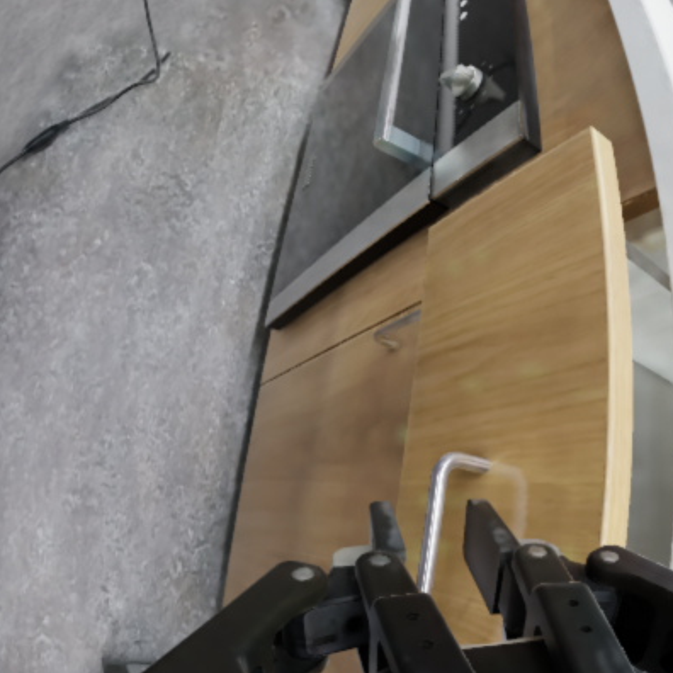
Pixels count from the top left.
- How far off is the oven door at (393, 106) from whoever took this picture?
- 21.4 in
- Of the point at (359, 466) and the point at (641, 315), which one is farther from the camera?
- the point at (359, 466)
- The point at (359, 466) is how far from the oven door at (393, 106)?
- 15.2 in
